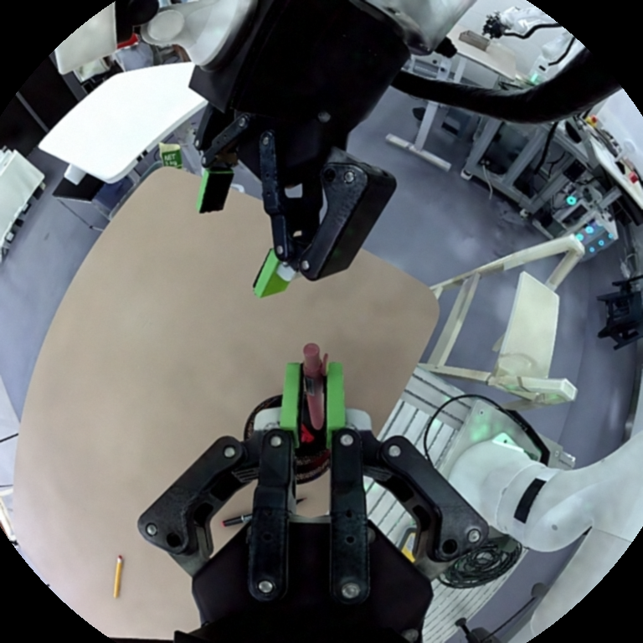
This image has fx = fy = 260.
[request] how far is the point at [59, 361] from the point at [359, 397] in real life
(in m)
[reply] 0.534 m
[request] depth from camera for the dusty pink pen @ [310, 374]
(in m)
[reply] 0.121 m
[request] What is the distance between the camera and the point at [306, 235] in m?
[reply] 0.139 m
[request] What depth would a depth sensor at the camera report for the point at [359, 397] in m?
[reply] 0.309 m
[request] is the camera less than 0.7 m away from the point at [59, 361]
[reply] yes
